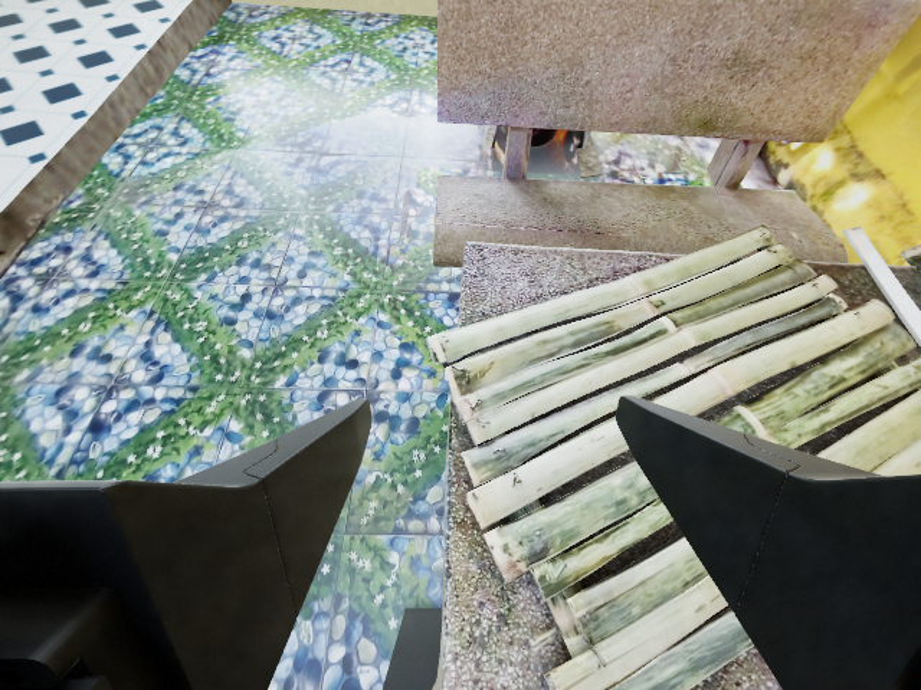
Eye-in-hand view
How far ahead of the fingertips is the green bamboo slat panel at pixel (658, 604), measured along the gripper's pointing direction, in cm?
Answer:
About 9.4 cm
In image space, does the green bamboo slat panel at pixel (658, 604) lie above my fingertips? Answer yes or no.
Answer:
No
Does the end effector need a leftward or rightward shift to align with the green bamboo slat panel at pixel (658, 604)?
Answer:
Right
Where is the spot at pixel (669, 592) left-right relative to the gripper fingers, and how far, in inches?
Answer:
6.9 in right
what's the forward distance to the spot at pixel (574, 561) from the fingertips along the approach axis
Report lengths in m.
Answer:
About 0.113 m
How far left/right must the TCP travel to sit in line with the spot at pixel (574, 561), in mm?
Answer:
93 mm right
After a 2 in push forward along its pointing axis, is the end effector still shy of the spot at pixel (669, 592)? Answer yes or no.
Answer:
Yes
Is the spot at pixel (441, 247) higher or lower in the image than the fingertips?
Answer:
Higher
